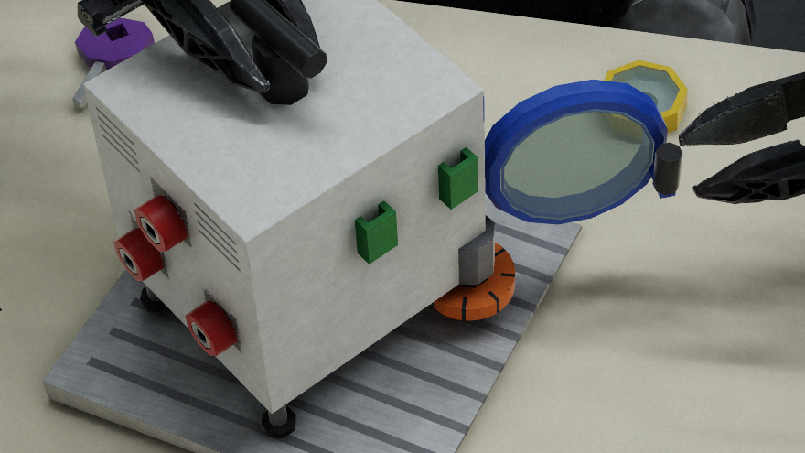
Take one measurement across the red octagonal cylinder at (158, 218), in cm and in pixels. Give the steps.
Actual size ≈ 2.3 cm
Opposite edges: (147, 201), (175, 245)
Apparent size = √((175 - 147)² + (245 - 201)²) = 52 px
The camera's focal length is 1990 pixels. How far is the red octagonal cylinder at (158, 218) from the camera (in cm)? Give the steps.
Depth = focal length × actual size / apparent size = 1990 × 2.3 / 52 = 88.0 cm
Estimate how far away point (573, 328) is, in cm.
100.4
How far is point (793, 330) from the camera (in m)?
1.000
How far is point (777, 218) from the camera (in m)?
1.050
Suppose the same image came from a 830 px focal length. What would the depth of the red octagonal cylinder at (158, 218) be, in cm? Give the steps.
Depth = focal length × actual size / apparent size = 830 × 2.3 / 52 = 36.7 cm
